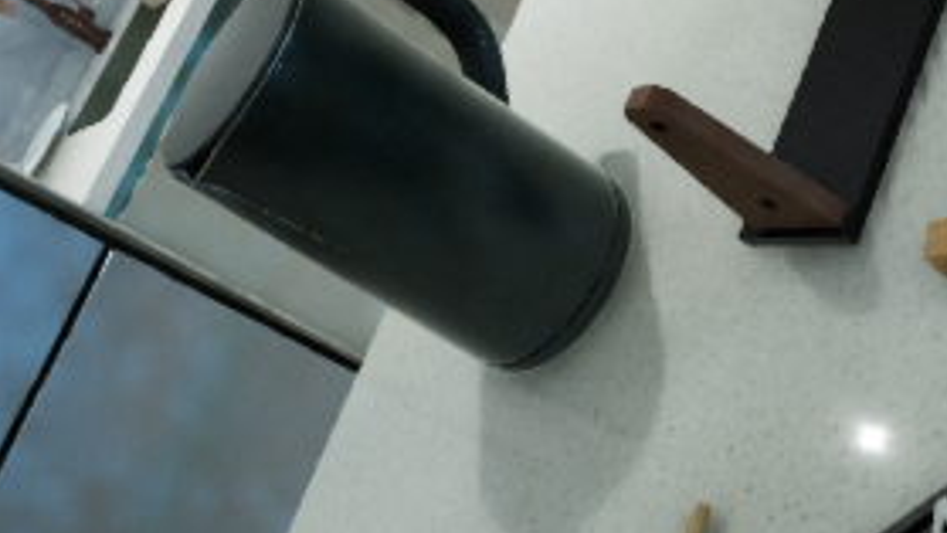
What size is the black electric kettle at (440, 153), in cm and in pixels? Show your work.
Physical span: about 24.3 cm
Endpoints: (224, 23), (607, 255)
Span in the image = sqrt((607 - 224)^2 + (255 - 23)^2) = 448 px
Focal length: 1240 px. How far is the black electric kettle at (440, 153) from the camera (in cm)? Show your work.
Depth = focal length * physical span / span in the image = 1240 * 24.3 / 448 = 67.3 cm
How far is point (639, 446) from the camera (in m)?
0.618
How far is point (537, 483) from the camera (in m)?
0.668
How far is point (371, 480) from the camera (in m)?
0.808
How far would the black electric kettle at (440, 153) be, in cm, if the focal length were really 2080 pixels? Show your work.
Depth = focal length * physical span / span in the image = 2080 * 24.3 / 448 = 112.8 cm
